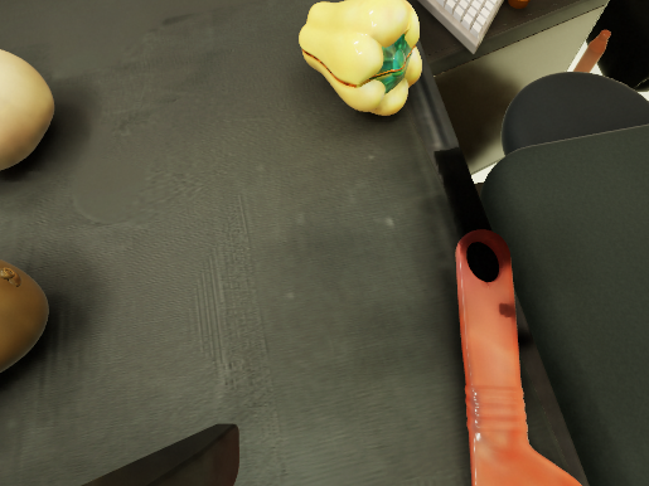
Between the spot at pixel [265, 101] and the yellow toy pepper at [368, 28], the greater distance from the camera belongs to the spot at pixel [265, 101].
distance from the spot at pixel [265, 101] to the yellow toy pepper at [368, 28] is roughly 7.5 cm
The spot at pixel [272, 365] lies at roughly 14.5 cm from the camera.
